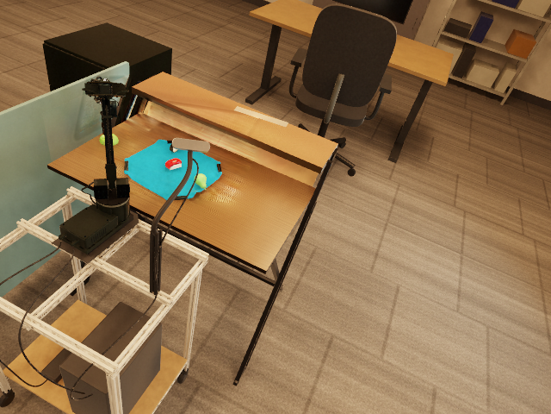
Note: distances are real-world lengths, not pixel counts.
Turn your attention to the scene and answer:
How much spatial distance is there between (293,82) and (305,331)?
1635 mm

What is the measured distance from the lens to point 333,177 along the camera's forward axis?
9.477ft

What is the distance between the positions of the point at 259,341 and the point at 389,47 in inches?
65.50

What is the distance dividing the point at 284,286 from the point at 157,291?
1.117m

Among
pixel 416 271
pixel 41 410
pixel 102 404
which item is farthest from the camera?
pixel 416 271

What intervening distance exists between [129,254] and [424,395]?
152.0 centimetres

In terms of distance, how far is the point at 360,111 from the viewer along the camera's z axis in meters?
2.669

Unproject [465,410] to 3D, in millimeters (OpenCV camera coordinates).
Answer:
(831, 887, 1757)

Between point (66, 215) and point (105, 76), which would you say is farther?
point (105, 76)

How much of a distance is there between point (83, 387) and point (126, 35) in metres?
1.881

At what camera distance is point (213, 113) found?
4.986 feet

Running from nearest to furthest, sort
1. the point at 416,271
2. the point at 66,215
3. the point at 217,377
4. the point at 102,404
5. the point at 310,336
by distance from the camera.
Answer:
the point at 102,404 → the point at 66,215 → the point at 217,377 → the point at 310,336 → the point at 416,271

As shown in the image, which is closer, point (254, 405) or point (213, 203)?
point (213, 203)

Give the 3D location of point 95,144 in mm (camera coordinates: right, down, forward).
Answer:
(-646, -224, 1438)

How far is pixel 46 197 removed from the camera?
1657mm

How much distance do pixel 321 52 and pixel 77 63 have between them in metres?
1.291

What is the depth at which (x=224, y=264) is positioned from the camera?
6.834 feet

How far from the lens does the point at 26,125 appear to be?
1415 mm

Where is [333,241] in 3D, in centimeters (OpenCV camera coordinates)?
(34.6, 20.2, 238.8)

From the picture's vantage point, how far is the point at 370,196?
9.216ft

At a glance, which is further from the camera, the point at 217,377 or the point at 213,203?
the point at 217,377

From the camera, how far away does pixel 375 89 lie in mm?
2377

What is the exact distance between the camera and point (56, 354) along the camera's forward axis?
1.403m
